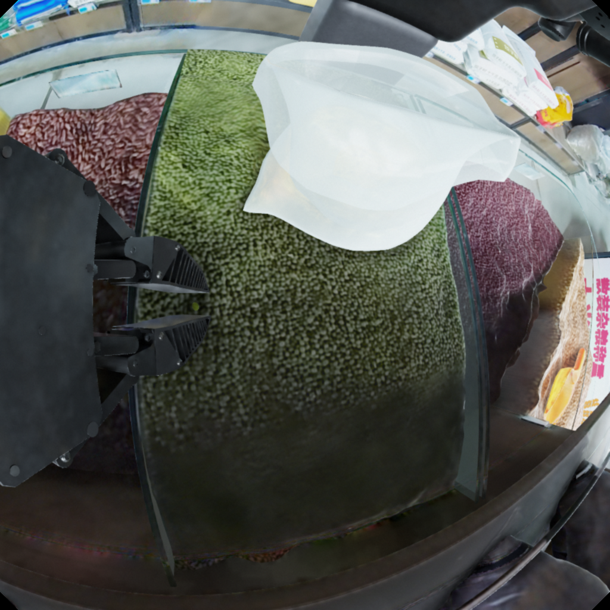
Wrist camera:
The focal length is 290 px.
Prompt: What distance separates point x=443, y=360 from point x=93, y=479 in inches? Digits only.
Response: 17

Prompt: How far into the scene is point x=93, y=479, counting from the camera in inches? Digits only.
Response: 10

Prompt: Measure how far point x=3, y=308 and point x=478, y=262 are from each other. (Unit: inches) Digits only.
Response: 25

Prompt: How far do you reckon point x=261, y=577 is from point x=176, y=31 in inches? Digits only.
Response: 68

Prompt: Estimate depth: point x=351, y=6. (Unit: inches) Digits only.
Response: 9

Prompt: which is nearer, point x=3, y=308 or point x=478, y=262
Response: point x=3, y=308

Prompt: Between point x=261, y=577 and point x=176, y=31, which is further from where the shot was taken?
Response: point x=176, y=31

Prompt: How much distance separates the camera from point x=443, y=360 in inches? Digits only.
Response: 10

